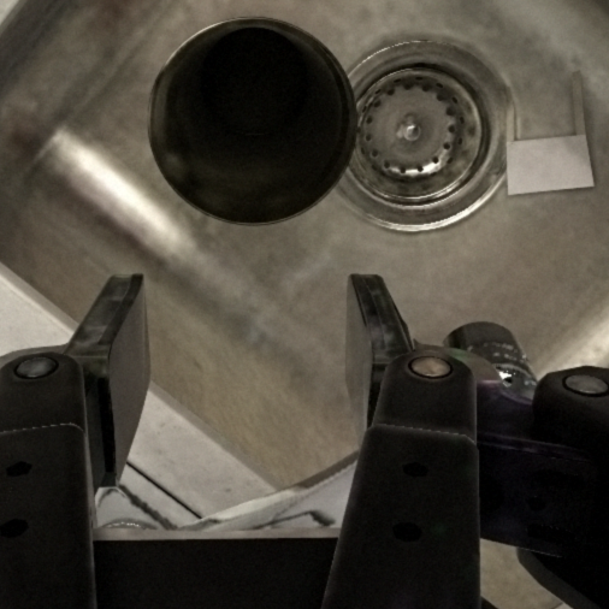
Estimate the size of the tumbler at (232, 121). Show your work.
True span ≈ 8.9 cm
Edges: (147, 121), (357, 121)
Span in the image = 357 - 147 = 210 px
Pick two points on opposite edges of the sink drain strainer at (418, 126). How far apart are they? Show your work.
True span ≈ 8.2 cm
Edges: (412, 199), (424, 66)
Span in the image = √((424 - 412)² + (199 - 66)²) = 134 px
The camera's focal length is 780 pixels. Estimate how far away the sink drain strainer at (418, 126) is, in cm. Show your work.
Distance from the camera = focal length × true span / span in the image = 780 × 8.2 / 134 = 47.7 cm
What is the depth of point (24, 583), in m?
0.060
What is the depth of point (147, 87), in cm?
45.7
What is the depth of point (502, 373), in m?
0.181
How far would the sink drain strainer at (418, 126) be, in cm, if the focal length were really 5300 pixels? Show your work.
Distance from the camera = focal length × true span / span in the image = 5300 × 8.2 / 134 = 324.3 cm
